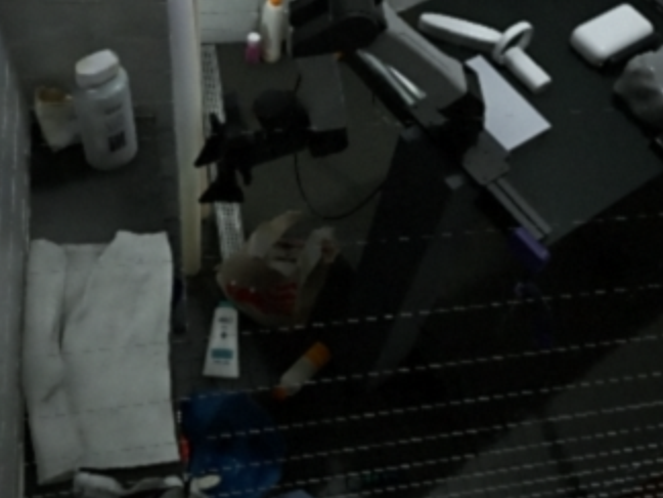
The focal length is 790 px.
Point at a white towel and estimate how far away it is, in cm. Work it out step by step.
Position in the image: (97, 322)
Edges: (22, 360), (167, 355)
Apparent size = √((167 - 22)² + (360 - 355)²) = 145 px
Real size ≈ 20.0 cm
Distance from the camera = focal length × real size / apparent size = 790 × 20.0 / 145 = 109.0 cm
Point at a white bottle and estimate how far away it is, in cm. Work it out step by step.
Position in the image: (103, 113)
Edges: (80, 126), (132, 115)
Apparent size = √((132 - 80)² + (126 - 115)²) = 53 px
Real size ≈ 8.4 cm
Distance from the camera = focal length × real size / apparent size = 790 × 8.4 / 53 = 125.2 cm
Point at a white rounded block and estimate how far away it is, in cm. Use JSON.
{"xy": [612, 42], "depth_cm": 161.4}
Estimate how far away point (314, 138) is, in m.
1.326
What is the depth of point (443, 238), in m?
1.504
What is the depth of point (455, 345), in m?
2.278
